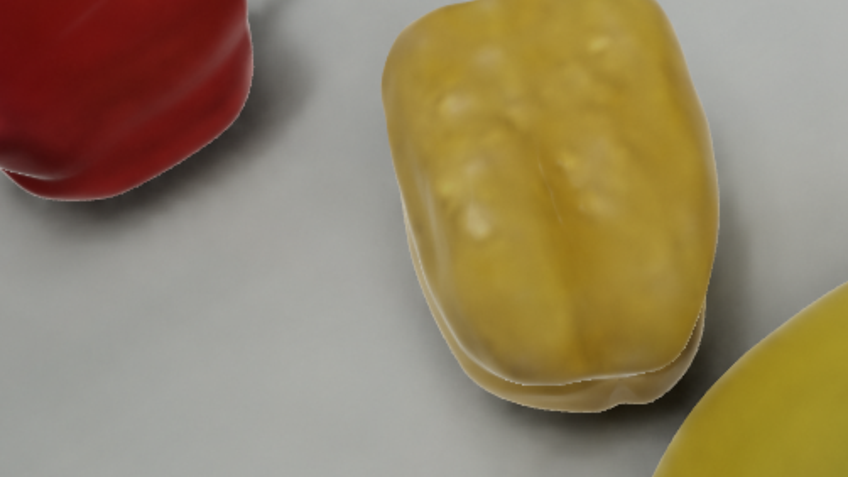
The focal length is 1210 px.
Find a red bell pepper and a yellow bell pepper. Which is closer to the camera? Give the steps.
Red bell pepper: at (129, 44), depth ≈ 27.2 cm
Yellow bell pepper: at (612, 210), depth ≈ 23.5 cm
Depths: 23.5 < 27.2
Closer: yellow bell pepper
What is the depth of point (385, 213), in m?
0.30
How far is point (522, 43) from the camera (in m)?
0.25
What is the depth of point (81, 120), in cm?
27.5
